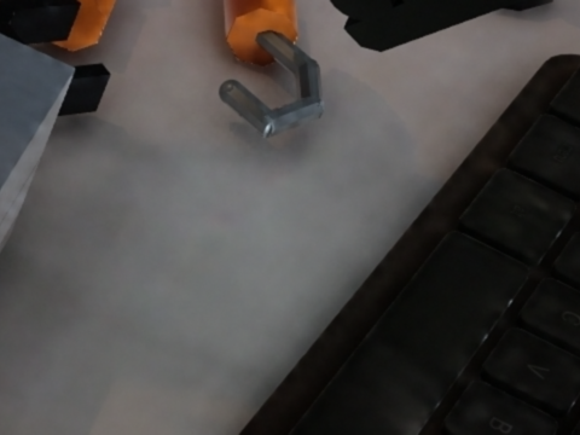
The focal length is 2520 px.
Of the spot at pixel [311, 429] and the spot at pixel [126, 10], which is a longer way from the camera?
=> The spot at pixel [126, 10] is deeper.
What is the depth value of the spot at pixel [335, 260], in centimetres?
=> Its depth is about 45.4 centimetres.
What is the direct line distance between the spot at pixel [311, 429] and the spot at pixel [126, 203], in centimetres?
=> About 6.6 centimetres apart.
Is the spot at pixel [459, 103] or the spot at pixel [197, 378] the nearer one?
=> Should be the spot at pixel [197, 378].
